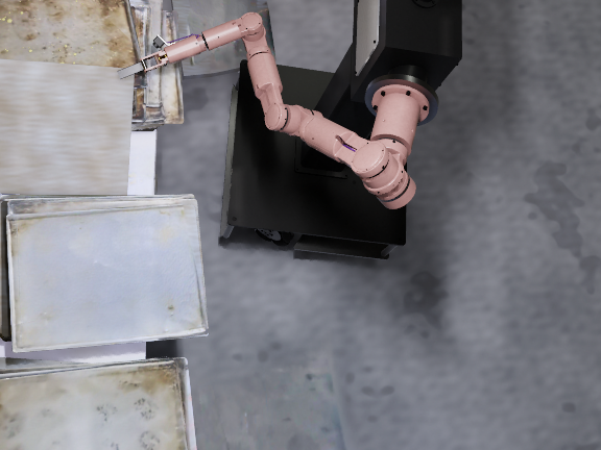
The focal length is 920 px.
The camera is separated from the baking tray near (21, 139) by 7.1 feet.
From where the picture was taken, pixel (187, 227) is about 7.2 feet away.
The depth of pixel (40, 331) is 6.7 feet.
